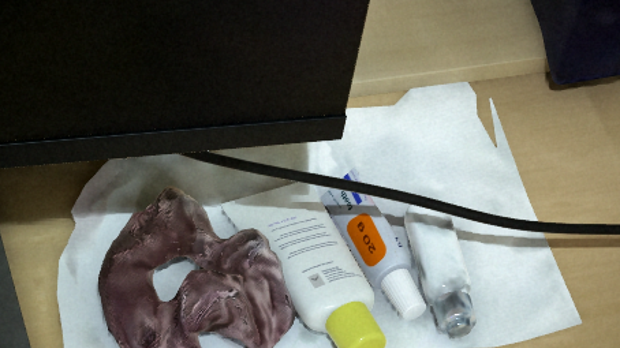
What is the distance between pixel column 574, row 294 and the purple scrunchie near column 161, row 336, measured point to point? Roughly is fine.
23 cm.

How far would I have to move to get from pixel column 276, row 152 to pixel column 507, row 246 in a straight line? Roughly is fine.
14 cm.

How long would a straight line from pixel column 604, row 62 to pixel column 578, row 14 be? Roughly is fine.
4 cm.

If I'm looking through this camera, how far away is the purple scrunchie near column 161, row 336? Roughly is fine.
108 cm.

